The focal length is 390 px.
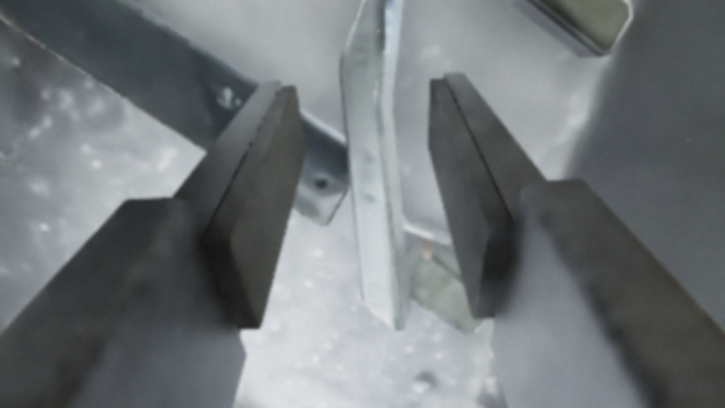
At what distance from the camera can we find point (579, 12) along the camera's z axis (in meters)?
0.08

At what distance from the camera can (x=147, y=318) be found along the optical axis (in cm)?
3.5

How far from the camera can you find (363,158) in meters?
0.10

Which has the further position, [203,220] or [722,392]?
[203,220]

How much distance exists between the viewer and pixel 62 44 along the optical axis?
10.4 centimetres

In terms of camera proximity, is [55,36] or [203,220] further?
[55,36]

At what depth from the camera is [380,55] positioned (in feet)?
0.29

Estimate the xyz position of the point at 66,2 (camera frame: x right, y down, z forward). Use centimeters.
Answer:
(-7.8, -5.4, 10.0)

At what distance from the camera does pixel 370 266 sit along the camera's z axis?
0.342ft

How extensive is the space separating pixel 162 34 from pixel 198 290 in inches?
3.39

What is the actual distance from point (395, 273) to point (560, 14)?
0.08 meters

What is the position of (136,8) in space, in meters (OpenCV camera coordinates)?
(-0.059, -0.052, 0.099)

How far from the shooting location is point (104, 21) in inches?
3.97

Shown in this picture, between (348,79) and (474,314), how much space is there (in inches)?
2.43

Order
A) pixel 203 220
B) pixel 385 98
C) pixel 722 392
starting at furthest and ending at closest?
1. pixel 385 98
2. pixel 203 220
3. pixel 722 392

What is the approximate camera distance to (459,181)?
58 millimetres
